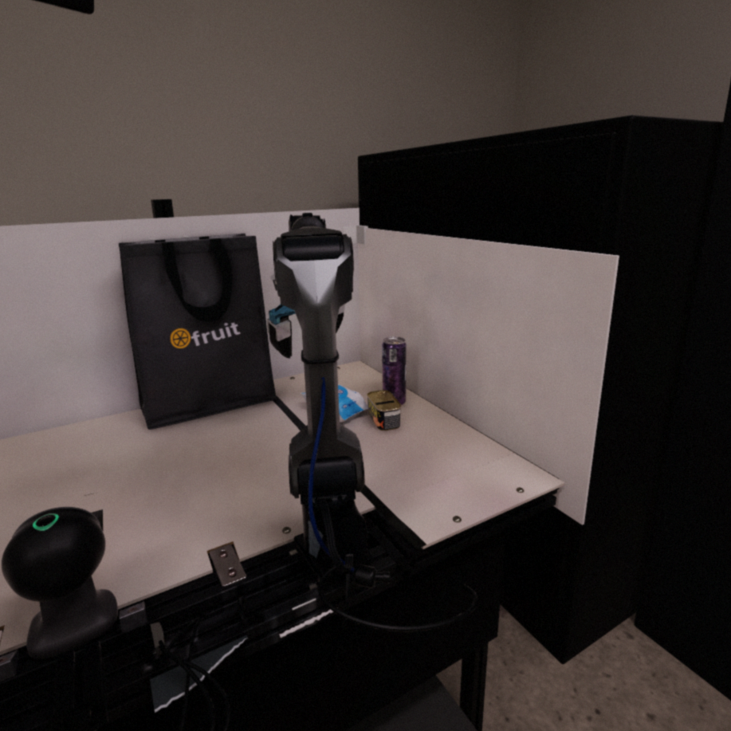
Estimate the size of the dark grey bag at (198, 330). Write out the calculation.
Physical size ≈ 41.0 cm
Edge pixels: (186, 237), (209, 415)
Apparent size = sqrt((209 - 186)^2 + (415 - 237)^2) = 179 px
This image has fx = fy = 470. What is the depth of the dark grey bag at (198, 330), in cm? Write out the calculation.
Distance from the camera = focal length * physical size / apparent size = 470 * 41.0 / 179 = 107.7 cm
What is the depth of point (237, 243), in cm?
103.4
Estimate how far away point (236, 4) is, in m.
1.800
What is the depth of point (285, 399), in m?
1.164
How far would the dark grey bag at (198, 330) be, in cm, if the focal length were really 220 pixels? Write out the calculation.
Distance from the camera = focal length * physical size / apparent size = 220 * 41.0 / 179 = 50.4 cm
